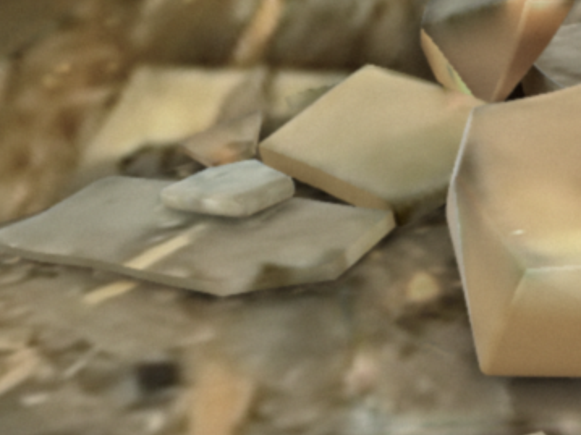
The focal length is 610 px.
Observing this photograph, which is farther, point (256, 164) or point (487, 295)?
point (256, 164)

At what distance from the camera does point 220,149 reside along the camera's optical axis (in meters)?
0.19

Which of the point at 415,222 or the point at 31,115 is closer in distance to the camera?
the point at 415,222

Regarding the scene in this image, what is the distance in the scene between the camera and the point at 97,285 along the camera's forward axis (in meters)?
0.15

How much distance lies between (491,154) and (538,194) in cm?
1.5

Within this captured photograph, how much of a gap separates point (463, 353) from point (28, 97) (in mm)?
152

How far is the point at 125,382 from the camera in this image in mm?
117

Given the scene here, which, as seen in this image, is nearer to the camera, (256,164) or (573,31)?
(256,164)

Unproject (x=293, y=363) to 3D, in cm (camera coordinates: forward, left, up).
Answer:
(10.8, -0.1, -2.5)

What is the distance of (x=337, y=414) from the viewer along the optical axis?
95mm

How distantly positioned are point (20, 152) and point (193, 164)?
0.05m

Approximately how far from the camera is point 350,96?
0.16m

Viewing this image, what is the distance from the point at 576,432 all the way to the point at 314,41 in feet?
0.46

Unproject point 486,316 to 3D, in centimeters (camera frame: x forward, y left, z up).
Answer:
(8.2, -2.7, -1.4)

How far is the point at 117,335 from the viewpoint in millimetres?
131

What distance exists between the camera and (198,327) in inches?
4.91

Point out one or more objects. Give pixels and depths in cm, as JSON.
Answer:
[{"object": "small pale grey stone", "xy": [220, 198], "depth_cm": 14.3}, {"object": "flat grey slab", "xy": [135, 233], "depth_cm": 15.8}, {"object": "small block offcut", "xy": [541, 188], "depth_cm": 7.9}, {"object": "small brown flake", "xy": [217, 151], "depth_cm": 18.5}, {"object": "small brown angular chunk", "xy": [473, 50], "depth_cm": 15.2}]

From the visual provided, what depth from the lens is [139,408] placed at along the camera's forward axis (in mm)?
110
